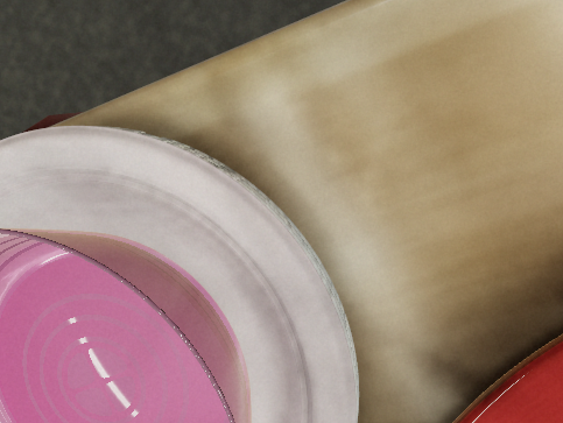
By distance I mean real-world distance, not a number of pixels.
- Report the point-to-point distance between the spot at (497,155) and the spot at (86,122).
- ~0.121 m
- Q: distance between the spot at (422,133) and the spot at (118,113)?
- ~0.091 m
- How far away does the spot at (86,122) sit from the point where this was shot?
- ~0.170 m
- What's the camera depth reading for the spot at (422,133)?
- ~0.152 m
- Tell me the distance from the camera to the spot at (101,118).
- ~0.169 m
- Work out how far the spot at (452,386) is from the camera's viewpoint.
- ~0.163 m
